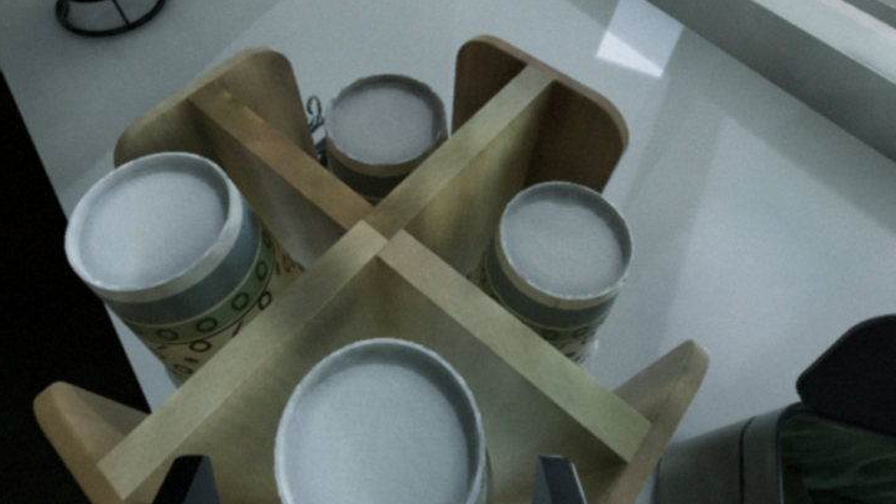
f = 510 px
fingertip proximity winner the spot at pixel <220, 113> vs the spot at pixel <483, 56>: the spot at pixel <220, 113>
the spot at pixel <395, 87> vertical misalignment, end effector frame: up: 4.2 centimetres
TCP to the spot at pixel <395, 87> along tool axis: 18.7 centimetres
